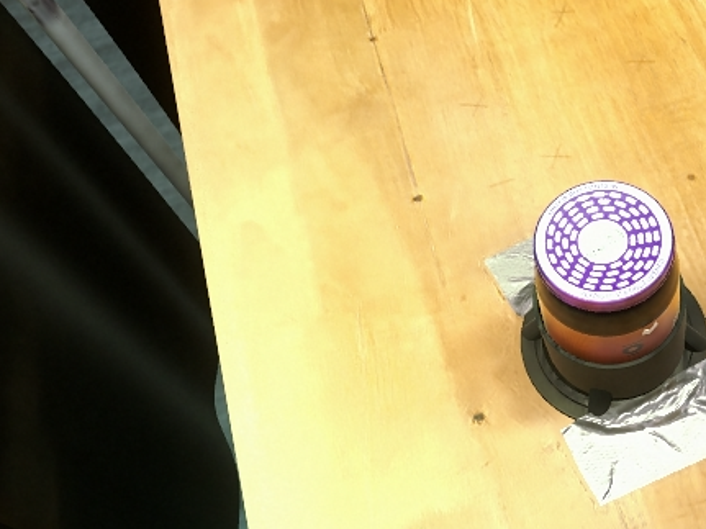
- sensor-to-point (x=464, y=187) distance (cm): 72
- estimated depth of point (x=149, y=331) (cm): 145
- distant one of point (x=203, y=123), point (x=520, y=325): point (x=203, y=123)
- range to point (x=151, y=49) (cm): 118
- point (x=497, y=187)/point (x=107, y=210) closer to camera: point (x=497, y=187)
